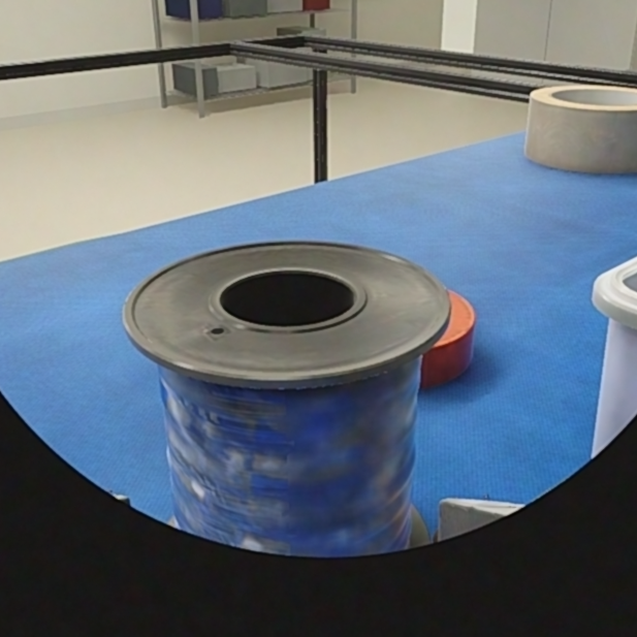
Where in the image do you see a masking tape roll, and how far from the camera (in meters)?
[577, 114], 0.583 meters

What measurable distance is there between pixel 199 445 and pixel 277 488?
0.068 feet

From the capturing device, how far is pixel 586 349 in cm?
34.1

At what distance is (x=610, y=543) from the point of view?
17 mm

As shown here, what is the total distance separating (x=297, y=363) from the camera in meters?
0.162

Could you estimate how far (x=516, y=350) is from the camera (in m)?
0.340

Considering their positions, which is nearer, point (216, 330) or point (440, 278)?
point (216, 330)

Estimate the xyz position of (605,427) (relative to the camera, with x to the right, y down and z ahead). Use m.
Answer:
(0.084, 0.032, 0.224)

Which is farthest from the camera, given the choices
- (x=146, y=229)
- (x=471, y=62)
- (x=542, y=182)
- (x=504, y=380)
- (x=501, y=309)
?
(x=471, y=62)

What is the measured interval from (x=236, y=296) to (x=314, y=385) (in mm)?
54

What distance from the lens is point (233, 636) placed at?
1.8 centimetres

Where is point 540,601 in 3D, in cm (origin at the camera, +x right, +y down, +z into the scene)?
(0.5, 0.6, 1.7)

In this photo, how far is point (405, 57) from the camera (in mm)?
1188

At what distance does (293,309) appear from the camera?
21.2 cm

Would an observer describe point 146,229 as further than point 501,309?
Yes

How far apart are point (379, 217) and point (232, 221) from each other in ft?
0.318

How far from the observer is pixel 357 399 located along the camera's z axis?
0.558 feet

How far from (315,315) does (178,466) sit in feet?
0.179
